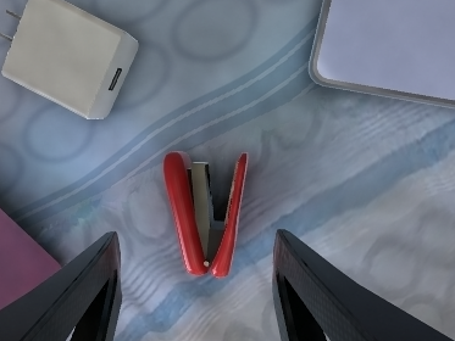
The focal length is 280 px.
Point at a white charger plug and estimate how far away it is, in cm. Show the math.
Pixel: (72, 65)
Edges: (40, 94), (83, 11)
Span in pixels = sqrt((83 - 40)**2 + (94 - 11)**2) = 93 px
Actual span ~ 4.7 cm
Depth = focal length * actual span / span in pixels = 280 * 4.7 / 93 = 14.2 cm
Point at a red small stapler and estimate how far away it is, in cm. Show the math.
Pixel: (194, 189)
Edges: (203, 273), (206, 162)
Span in pixels = sqrt((206 - 203)**2 + (273 - 162)**2) = 111 px
Actual span ~ 5.7 cm
Depth = focal length * actual span / span in pixels = 280 * 5.7 / 111 = 14.4 cm
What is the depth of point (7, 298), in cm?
13.0
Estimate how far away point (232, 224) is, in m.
0.135
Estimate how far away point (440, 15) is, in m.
0.135
